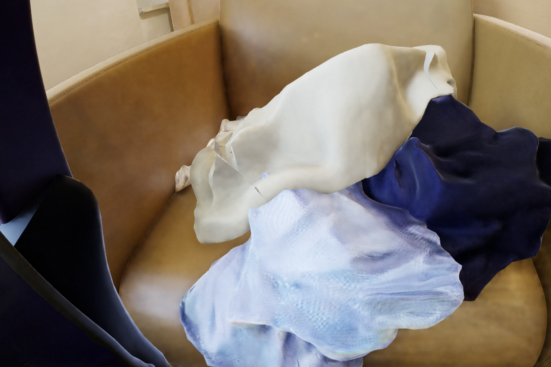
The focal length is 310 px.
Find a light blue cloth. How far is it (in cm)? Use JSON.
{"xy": [268, 305], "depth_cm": 24.8}
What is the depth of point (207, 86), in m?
0.600
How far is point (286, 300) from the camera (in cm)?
25.2
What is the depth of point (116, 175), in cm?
36.4
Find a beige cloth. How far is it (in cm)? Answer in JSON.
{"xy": [309, 145], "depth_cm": 32.3}
